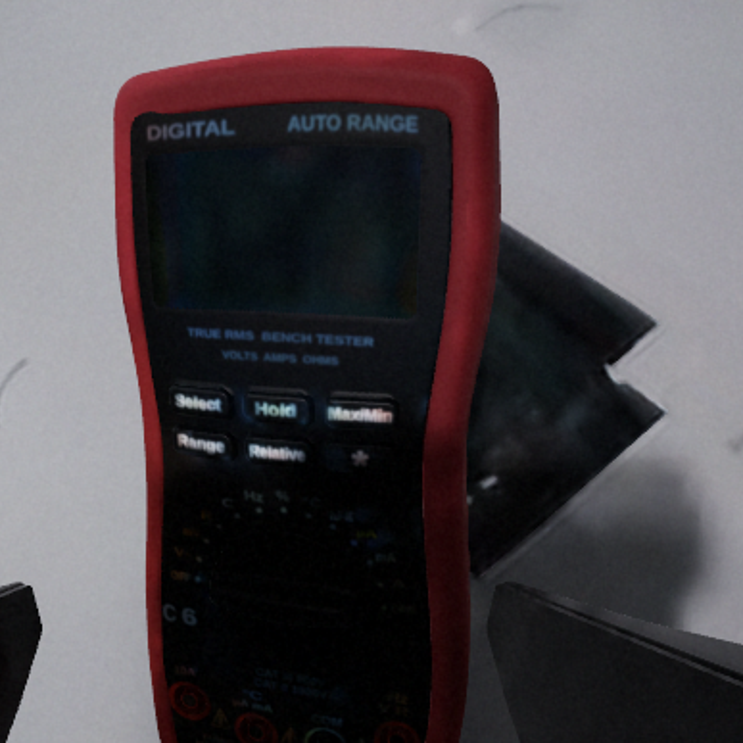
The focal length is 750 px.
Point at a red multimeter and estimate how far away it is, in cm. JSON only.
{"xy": [265, 530], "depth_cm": 16.7}
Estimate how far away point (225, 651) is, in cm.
18.2
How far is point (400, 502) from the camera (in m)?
0.158
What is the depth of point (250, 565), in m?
0.171
